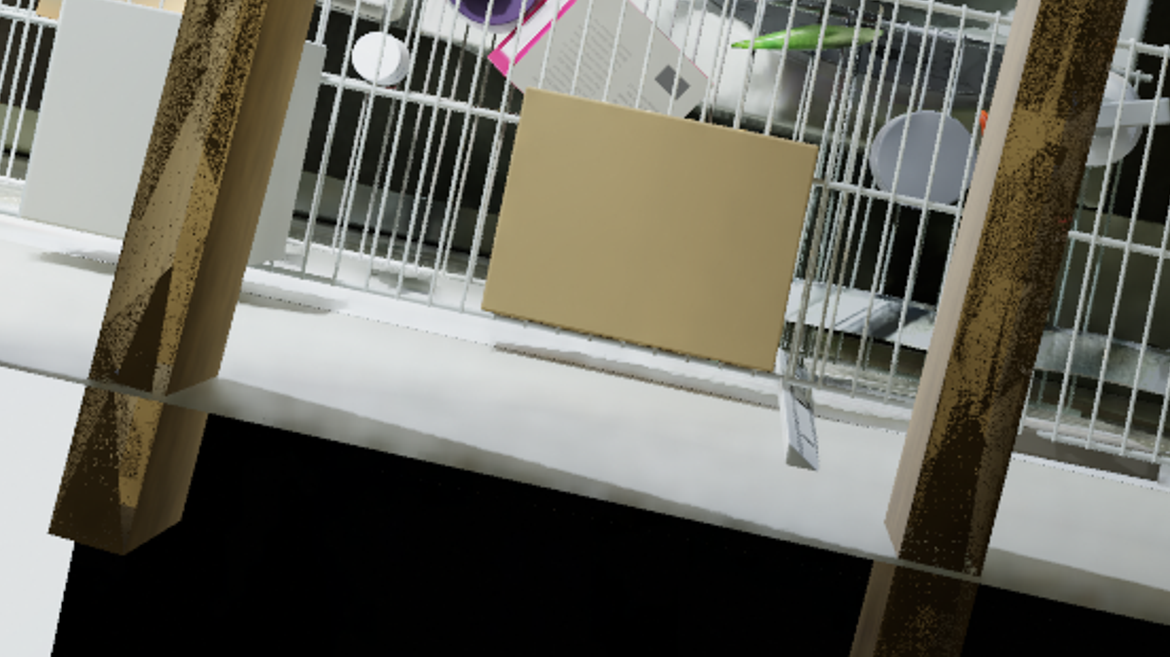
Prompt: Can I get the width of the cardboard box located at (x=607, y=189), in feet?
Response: About 0.7 ft.

